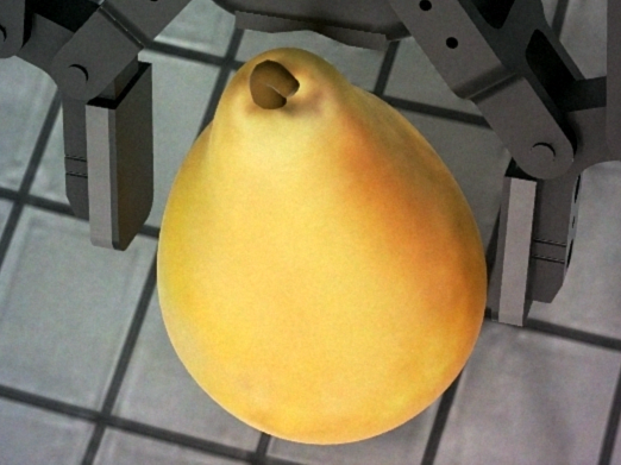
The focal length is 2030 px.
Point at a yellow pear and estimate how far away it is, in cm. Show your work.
Position in the image: (353, 243)
Opposite edges: (179, 167), (463, 366)
Size in the image = √((463 − 179)² + (366 − 167)²) = 347 px
True size ≈ 7.3 cm
Depth = focal length × true size ÷ size in the image = 2030 × 7.3 ÷ 347 = 42.7 cm
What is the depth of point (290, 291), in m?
0.404
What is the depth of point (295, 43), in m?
0.504
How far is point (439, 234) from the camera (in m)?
0.415
